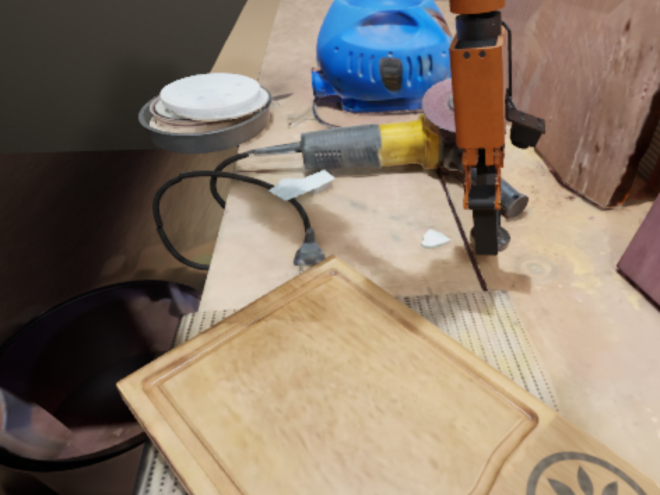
Work out how far the white disc @ (193,101) is from the camera's viewpoint.
30.1 inches

Estimate the distance from the camera to the round grey tray @ (225,143).
29.5 inches

The blue blower @ (383,39) vs the light brown wooden board @ (281,446): is the first one nearer the camera? True or false?
false

Looking at this photo, what's the depth of the yellow angle grinder @ (438,139)?
25.2 inches

what is distance of the spot at pixel (596,120) to the camera
22.4 inches

Which is farther away in this picture, the spot at pixel (53,403) or the spot at pixel (436,181)?
the spot at pixel (53,403)

What's the depth of the spot at pixel (456,221) in this frame?
23.9 inches

